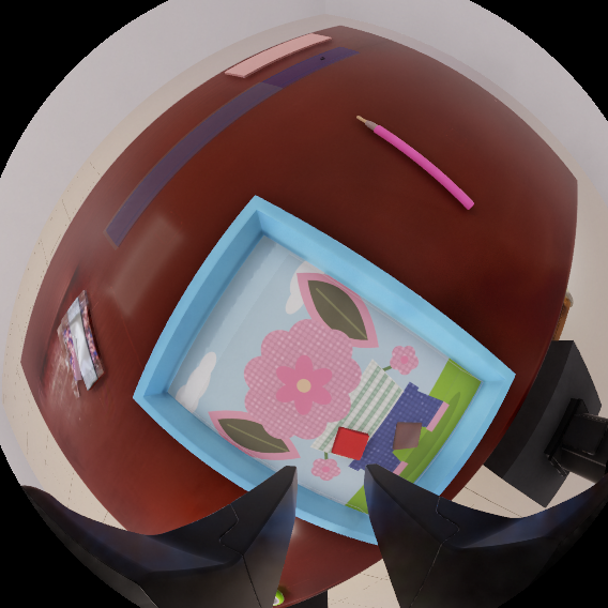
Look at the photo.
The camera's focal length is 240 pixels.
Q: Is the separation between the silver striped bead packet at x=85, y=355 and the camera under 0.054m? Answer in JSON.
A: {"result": false}
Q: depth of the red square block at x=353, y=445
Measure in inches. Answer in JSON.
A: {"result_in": 4.3}
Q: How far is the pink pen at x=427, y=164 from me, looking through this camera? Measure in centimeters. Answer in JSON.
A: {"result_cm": 12.9}
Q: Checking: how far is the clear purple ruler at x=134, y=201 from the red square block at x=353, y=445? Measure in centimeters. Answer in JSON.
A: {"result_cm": 22.7}
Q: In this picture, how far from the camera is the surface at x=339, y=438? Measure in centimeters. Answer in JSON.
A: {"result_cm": 11.2}
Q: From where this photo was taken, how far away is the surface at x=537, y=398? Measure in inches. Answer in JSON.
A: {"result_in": 4.8}
